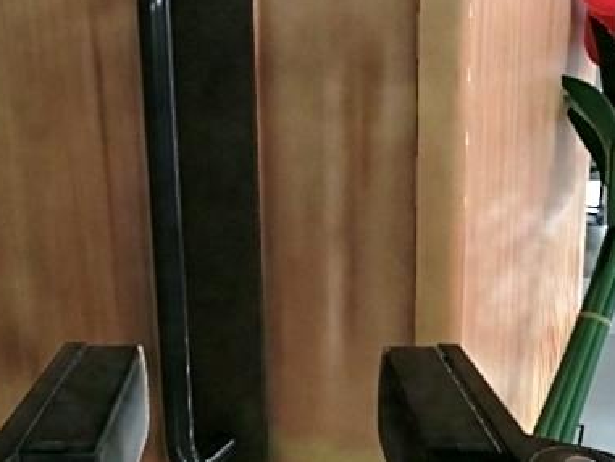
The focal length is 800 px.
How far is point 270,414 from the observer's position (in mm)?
272

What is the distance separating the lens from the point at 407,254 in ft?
0.776

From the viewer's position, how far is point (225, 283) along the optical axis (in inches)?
10.25

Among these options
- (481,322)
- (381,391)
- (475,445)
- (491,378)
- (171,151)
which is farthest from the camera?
(491,378)

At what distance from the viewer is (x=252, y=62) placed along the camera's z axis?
0.237 metres

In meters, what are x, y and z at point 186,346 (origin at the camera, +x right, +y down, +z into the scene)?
(-0.036, 0.034, 0.240)

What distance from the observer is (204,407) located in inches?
10.89

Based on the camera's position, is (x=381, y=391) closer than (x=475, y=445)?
No

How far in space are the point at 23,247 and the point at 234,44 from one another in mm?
125

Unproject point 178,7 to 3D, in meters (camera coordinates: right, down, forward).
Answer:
(-0.040, -0.069, 0.242)

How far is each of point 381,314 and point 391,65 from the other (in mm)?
75

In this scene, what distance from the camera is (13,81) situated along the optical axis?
0.284m

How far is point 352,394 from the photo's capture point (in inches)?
10.10

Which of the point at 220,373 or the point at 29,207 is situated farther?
the point at 29,207

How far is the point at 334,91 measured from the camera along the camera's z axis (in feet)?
0.765

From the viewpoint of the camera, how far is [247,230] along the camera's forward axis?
0.826 feet

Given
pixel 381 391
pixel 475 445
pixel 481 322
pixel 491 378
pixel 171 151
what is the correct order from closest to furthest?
pixel 475 445 < pixel 381 391 < pixel 171 151 < pixel 481 322 < pixel 491 378

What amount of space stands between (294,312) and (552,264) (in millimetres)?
196

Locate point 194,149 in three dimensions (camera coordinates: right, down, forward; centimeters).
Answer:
(-3.6, -2.6, 25.2)

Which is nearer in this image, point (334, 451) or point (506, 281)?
point (334, 451)

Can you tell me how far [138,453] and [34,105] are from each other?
7.09 inches

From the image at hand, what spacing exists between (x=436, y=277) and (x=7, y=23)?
0.175 metres

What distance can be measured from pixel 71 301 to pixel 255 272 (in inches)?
3.37
